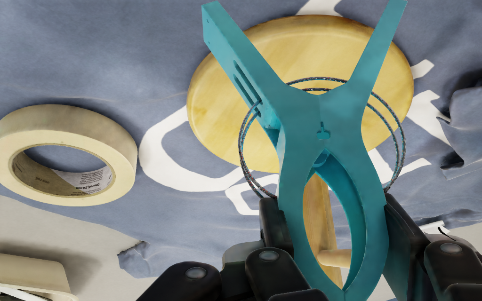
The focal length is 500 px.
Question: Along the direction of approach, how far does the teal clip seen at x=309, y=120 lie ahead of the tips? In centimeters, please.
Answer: Approx. 0.8 cm.

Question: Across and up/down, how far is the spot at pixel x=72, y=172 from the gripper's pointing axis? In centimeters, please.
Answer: 16.9 cm left / 7.8 cm down.

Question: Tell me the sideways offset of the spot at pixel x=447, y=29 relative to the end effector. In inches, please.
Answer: 4.4 in right.

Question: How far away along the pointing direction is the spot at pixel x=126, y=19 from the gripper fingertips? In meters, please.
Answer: Approx. 0.162 m.

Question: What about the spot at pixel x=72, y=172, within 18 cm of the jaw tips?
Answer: No.

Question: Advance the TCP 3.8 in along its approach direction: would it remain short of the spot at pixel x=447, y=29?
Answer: Yes.

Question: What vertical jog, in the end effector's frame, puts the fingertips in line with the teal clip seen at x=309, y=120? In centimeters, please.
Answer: 3.4 cm up.

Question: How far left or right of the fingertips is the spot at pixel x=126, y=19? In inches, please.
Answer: 3.6 in left.

